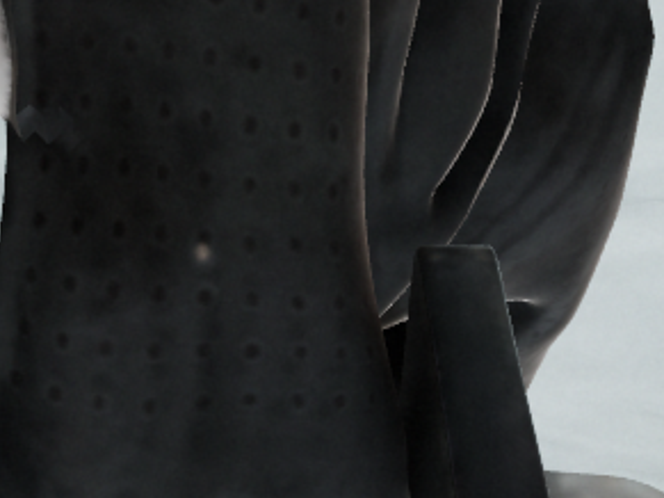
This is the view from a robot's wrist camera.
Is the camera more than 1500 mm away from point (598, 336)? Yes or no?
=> no
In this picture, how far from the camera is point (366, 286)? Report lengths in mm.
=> 140 mm
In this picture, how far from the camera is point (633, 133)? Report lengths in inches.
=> 9.0 in
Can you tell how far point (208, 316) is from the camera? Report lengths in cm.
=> 13.1 cm
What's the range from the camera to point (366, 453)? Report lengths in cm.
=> 14.4 cm
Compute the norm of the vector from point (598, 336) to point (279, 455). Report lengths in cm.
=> 59.5 cm
